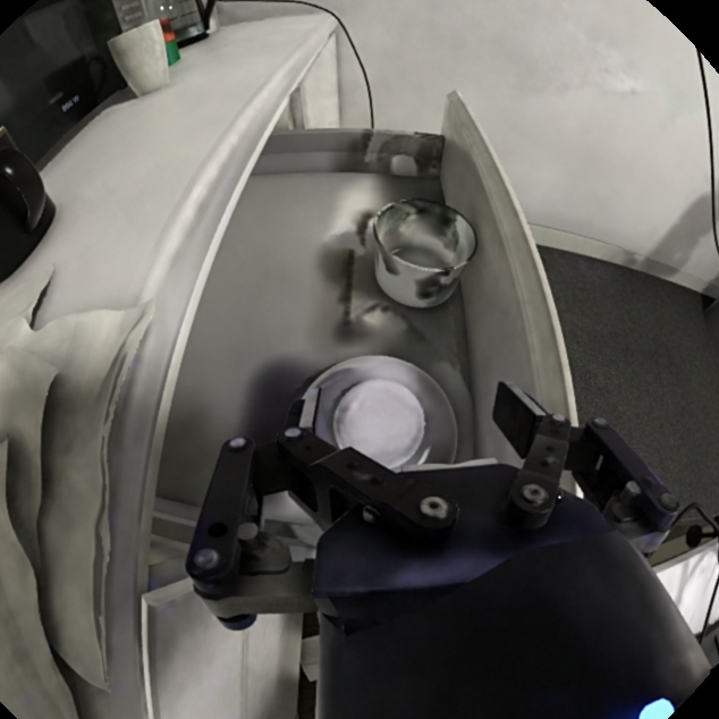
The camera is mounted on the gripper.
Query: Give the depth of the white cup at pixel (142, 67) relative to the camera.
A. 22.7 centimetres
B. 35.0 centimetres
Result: A
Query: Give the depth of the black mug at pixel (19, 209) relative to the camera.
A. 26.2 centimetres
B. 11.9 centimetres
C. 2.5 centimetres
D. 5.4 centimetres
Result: B
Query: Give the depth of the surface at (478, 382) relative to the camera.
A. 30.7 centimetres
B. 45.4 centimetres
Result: A
